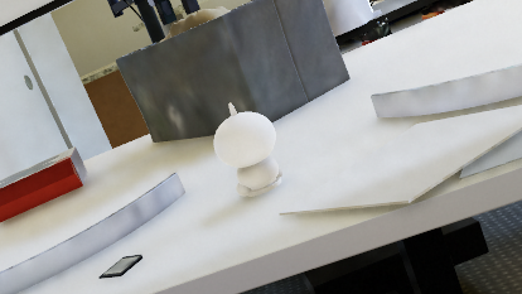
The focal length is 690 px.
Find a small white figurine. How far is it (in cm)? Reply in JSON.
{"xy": [255, 133], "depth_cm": 51.3}
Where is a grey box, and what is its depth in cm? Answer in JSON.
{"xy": [303, 59], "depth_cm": 79.5}
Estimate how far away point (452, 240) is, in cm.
172.0
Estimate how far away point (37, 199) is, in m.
0.918
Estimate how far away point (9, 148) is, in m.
2.115
